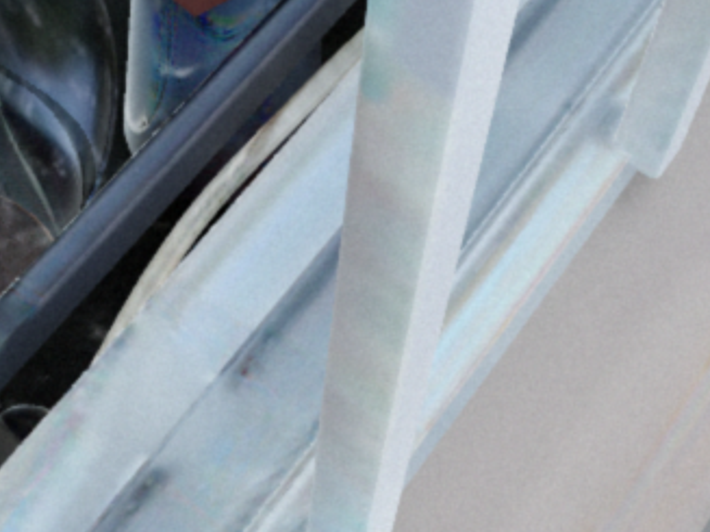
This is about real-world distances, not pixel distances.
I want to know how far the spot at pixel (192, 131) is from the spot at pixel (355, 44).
7.4 centimetres
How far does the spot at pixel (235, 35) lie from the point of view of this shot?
52.0 centimetres
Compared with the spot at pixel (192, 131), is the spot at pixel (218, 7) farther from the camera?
yep
